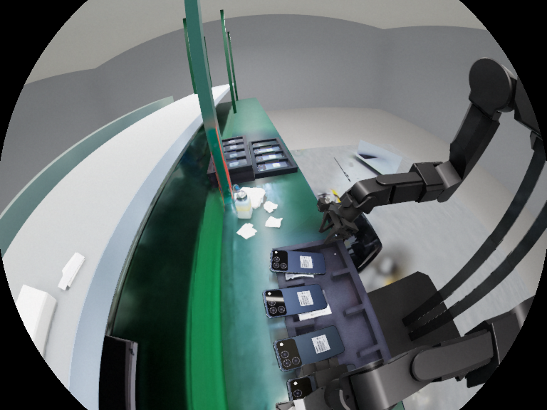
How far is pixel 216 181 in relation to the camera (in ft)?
2.935

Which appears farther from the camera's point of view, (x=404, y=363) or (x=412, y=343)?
(x=412, y=343)

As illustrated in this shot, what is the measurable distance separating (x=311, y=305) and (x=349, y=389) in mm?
275

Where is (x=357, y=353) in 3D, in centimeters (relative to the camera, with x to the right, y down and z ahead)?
(19.4, 34.5, 31.9)

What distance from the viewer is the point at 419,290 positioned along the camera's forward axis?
82.5cm

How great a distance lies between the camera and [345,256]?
0.521 metres

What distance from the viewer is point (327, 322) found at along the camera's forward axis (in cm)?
40.1

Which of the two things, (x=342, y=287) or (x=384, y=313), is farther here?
(x=384, y=313)

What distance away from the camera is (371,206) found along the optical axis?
453 mm

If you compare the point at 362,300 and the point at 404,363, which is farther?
the point at 362,300

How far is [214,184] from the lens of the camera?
90.3 cm

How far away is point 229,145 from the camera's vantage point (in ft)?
3.880

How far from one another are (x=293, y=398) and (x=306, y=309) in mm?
222

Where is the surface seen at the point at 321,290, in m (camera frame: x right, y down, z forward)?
(0.129, 0.229, 0.467)

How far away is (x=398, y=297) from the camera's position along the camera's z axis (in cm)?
82.8

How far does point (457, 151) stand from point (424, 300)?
902 millimetres

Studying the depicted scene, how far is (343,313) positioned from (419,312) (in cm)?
57.4
